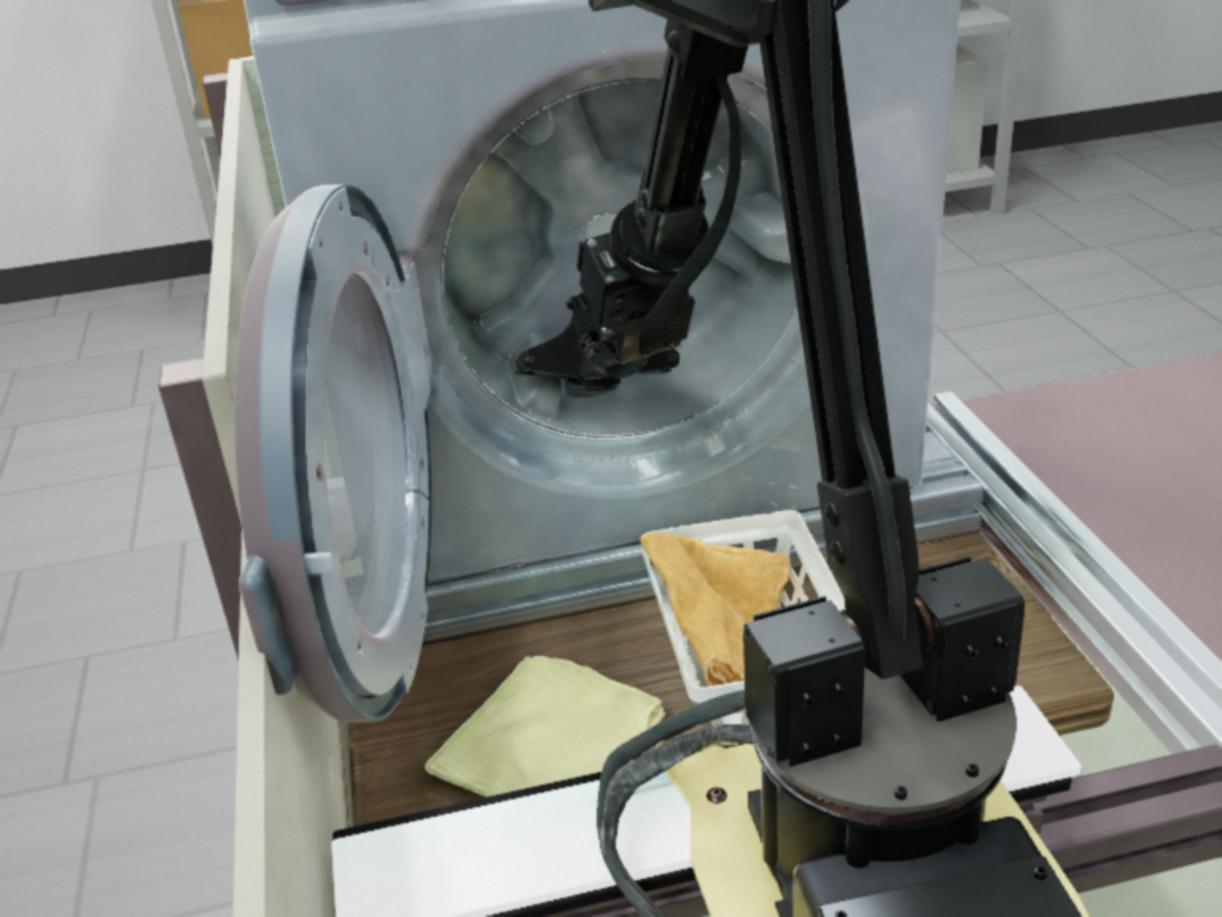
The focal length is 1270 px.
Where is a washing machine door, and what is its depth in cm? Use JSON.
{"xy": [311, 513], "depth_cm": 49.0}
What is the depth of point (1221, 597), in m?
0.997
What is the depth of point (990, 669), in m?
0.463
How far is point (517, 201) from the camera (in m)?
0.815
